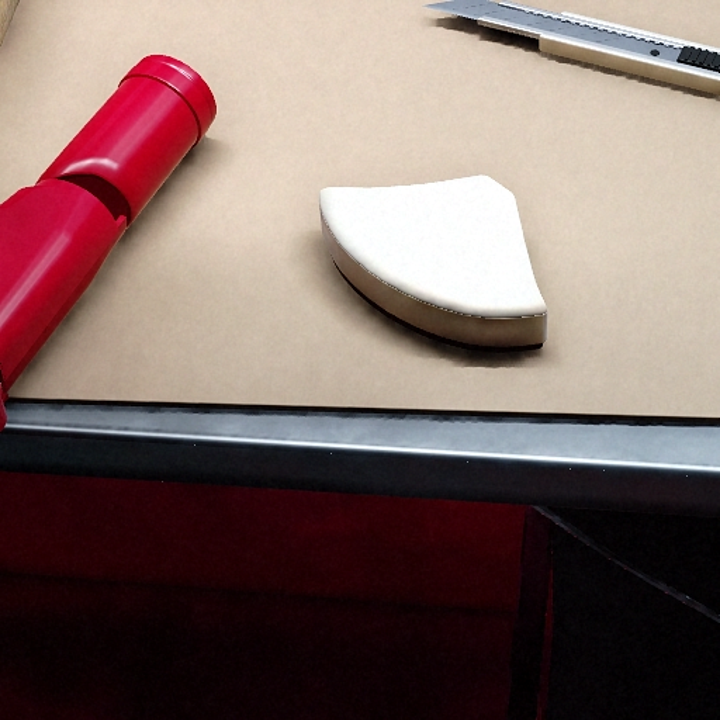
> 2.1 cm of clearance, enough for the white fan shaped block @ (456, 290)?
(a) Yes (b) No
(b) No
